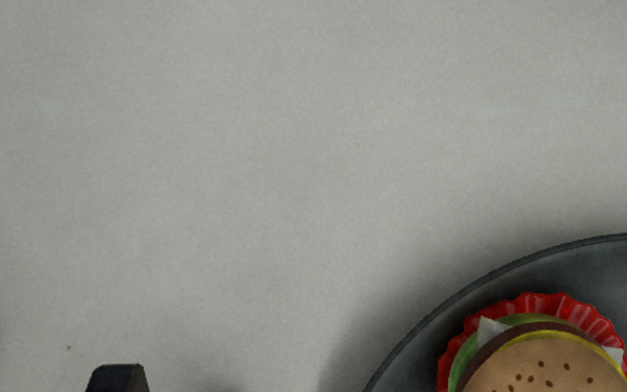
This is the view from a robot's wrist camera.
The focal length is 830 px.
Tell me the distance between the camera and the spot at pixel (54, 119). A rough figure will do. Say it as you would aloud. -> Fourteen inches.
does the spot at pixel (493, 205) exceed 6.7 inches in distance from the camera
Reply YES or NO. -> YES.
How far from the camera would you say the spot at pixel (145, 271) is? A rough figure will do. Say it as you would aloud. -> Fourteen inches.
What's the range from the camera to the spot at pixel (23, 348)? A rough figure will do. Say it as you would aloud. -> Fifteen inches.
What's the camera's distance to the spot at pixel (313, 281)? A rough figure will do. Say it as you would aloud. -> Fourteen inches.
